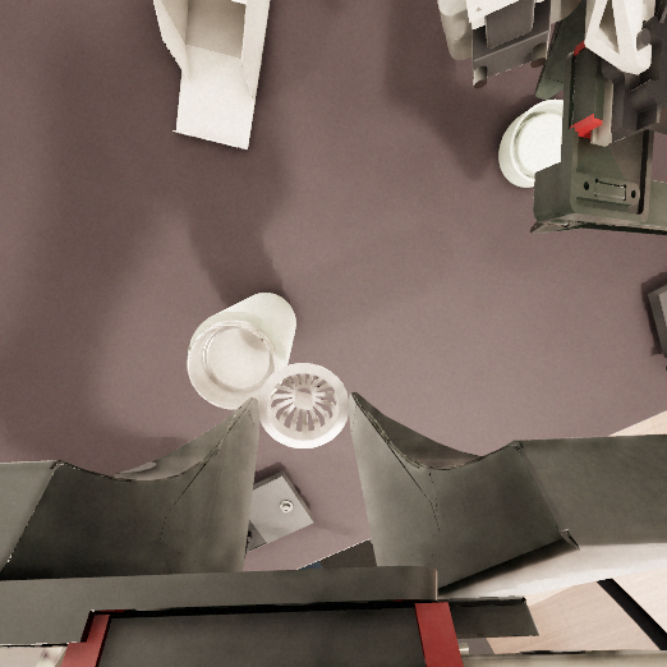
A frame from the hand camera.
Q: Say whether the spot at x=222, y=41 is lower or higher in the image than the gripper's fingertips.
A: Higher.
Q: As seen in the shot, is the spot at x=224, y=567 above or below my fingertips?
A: Below.
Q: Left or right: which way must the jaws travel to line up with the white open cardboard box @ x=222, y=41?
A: Left.
